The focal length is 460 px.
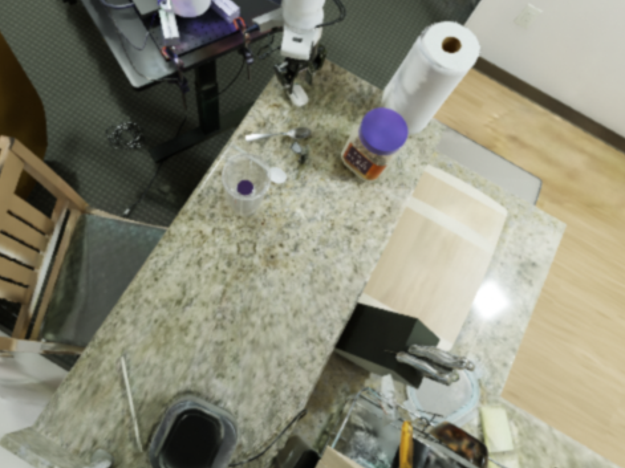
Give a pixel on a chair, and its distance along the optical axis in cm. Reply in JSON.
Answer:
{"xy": [77, 293], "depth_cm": 136.3}

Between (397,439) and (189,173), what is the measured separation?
1.508 meters

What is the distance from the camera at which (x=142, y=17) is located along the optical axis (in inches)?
57.50

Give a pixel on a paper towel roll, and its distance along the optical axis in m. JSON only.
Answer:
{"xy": [423, 80], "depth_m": 1.085}

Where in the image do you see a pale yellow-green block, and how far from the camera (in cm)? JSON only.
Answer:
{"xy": [499, 432], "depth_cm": 121.7}

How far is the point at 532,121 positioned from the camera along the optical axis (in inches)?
101.65

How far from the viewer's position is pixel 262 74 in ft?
7.821

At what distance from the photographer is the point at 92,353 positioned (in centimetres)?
101.5

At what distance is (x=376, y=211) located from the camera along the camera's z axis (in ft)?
4.007

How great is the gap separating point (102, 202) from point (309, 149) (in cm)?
126.5

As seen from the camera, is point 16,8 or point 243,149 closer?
point 243,149

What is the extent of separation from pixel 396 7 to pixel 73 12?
67.90 inches

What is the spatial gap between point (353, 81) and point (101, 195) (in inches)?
53.01

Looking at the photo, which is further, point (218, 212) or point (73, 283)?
point (73, 283)

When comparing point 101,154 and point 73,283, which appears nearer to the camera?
point 73,283

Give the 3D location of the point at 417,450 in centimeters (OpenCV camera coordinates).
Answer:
(24.1, 50.0, 109.1)

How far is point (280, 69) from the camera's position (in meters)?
1.112

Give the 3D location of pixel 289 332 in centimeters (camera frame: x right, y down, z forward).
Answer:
(-5.5, 23.2, 110.1)

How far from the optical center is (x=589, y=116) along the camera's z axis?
99.13 inches

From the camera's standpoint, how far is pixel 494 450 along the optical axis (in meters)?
1.203
